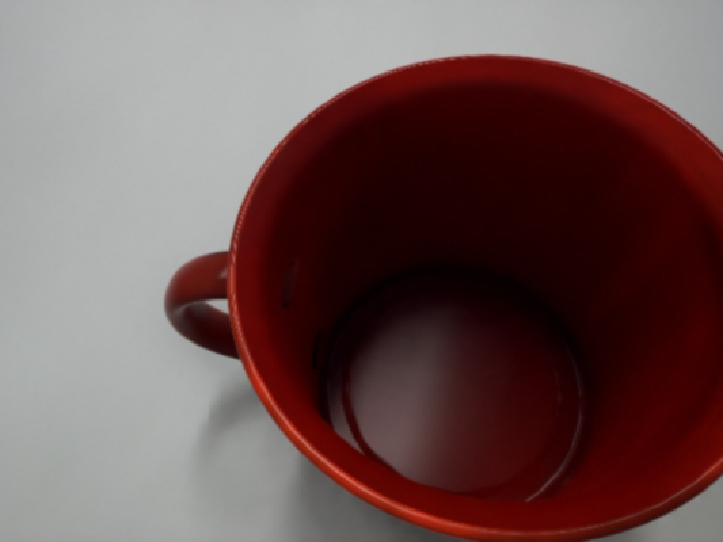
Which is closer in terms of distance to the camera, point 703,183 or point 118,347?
point 703,183

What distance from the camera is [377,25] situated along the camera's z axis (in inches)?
9.64

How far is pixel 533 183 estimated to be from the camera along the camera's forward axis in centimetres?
14.1

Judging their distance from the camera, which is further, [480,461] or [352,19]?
[352,19]

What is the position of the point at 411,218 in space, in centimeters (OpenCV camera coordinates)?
(1.4, -1.4, 16.0)

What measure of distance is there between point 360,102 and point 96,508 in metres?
0.130

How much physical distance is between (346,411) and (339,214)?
0.197 ft

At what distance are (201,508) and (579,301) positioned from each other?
117 millimetres

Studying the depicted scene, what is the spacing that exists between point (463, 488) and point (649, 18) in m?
0.199

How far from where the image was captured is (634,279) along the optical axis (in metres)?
0.132

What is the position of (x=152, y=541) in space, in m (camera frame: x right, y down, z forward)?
(-0.056, 0.072, 0.154)

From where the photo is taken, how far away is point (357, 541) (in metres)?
0.152

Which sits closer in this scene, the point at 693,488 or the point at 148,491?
the point at 693,488

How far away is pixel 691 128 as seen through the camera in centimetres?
10.7

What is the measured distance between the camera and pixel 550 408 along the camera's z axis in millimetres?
163

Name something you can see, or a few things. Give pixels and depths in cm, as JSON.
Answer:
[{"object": "red cup", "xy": [589, 325], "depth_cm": 16.0}]

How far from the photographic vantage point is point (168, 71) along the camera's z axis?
23.9 cm

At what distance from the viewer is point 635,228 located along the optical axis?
126mm
